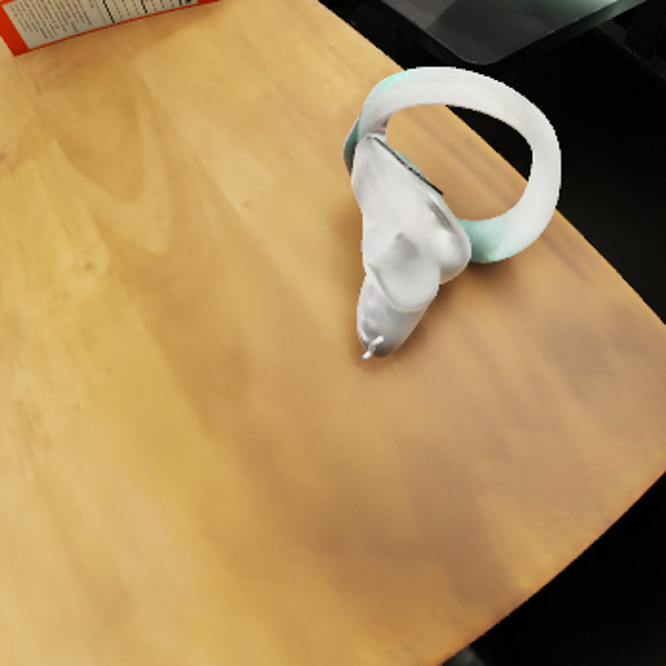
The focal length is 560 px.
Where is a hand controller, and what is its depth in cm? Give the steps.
Position in the image: (439, 249)
Edge pixels: (363, 216), (557, 200)
Span in pixels = √((557 − 363)² + (216 − 200)²) = 195 px
Real span ≈ 8.5 cm
Depth = focal length × real span ÷ span in pixels = 560 × 8.5 ÷ 195 = 24.4 cm
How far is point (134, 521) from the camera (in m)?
0.235
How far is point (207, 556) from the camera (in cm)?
22.8
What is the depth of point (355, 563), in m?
0.224
